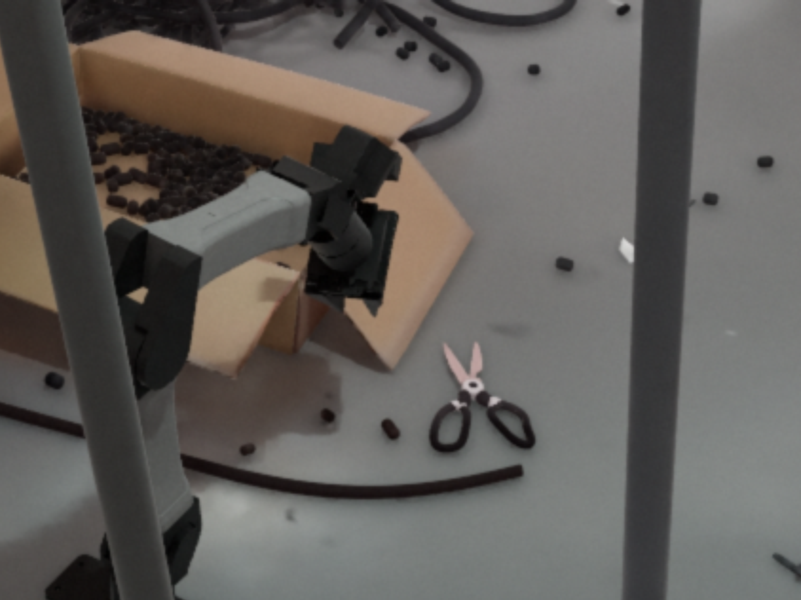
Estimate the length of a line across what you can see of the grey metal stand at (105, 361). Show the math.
Real size ≈ 3.6 cm
Edges: (70, 369), (126, 358)
Size in pixels = √((126 − 70)² + (369 − 358)²) = 57 px
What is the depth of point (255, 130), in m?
2.482
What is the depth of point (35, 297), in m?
2.135
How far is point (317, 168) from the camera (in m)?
1.867
